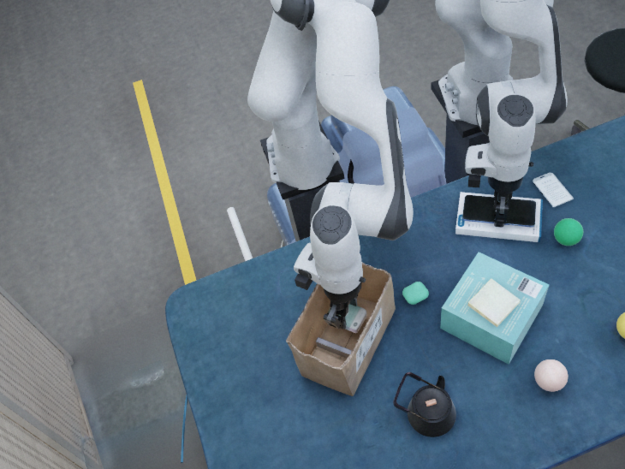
am i right that the white usb hub box at [513, 233] is further from camera than the black kettle at [420, 427] -> Yes.
From the spot at pixel [528, 14], how far is the black kettle at [420, 427] in m? -> ~0.81 metres.
Is the green ball at [569, 233] or the spot at pixel [315, 209] the nearer one? -> The spot at pixel [315, 209].
Looking at this photo, what's the depth of the spot at pixel [440, 415] in m? -> ~1.33 metres.
